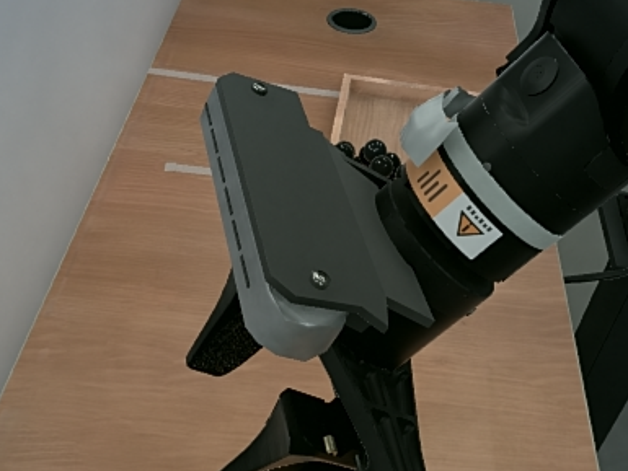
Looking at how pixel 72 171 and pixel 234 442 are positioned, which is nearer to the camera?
pixel 234 442

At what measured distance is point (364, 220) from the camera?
0.268 meters

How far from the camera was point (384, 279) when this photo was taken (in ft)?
0.809

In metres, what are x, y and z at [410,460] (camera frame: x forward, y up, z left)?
(0.279, -0.080, -0.034)

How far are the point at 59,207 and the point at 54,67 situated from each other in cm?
11.8

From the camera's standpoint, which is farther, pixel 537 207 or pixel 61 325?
pixel 61 325

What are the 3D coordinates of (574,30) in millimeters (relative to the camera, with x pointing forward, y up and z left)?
(254, 66, -83)

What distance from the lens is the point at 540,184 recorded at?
0.832 feet

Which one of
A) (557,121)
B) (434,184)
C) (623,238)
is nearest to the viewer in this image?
(557,121)

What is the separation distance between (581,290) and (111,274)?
3.430 feet

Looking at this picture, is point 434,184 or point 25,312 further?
point 25,312

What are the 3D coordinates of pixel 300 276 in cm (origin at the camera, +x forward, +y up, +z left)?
(22.4, -1.1, 0.4)

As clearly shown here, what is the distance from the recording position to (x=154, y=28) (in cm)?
93.9

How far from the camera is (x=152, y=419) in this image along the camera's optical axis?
58.8cm

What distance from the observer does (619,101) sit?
0.238 meters

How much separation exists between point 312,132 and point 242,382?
0.368 m

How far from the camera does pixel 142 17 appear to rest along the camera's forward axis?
0.884 meters

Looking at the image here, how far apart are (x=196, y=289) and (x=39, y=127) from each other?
180mm

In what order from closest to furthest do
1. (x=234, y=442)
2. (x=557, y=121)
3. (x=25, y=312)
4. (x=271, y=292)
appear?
(x=271, y=292) < (x=557, y=121) < (x=234, y=442) < (x=25, y=312)

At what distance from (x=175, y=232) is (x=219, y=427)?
21.6 cm

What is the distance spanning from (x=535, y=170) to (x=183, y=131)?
2.097ft

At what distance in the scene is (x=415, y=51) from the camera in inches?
39.66

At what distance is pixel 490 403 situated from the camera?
2.026 feet
